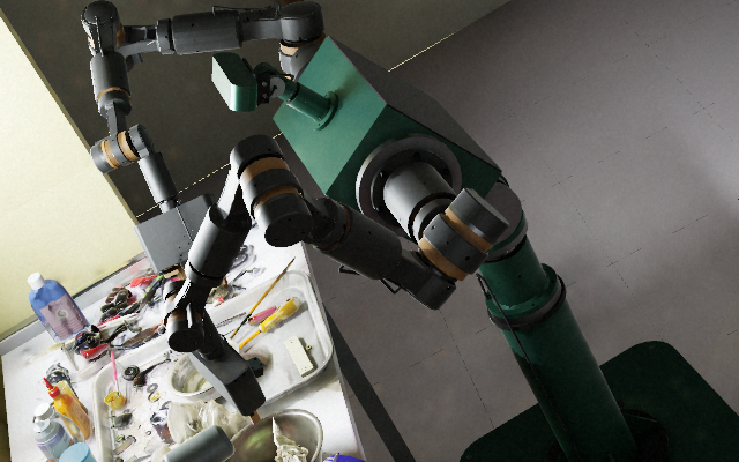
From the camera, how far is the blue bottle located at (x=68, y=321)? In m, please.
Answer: 3.16 meters.
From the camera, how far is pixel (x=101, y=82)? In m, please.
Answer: 2.83 meters.
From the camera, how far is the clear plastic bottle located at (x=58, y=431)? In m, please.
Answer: 2.64 meters.
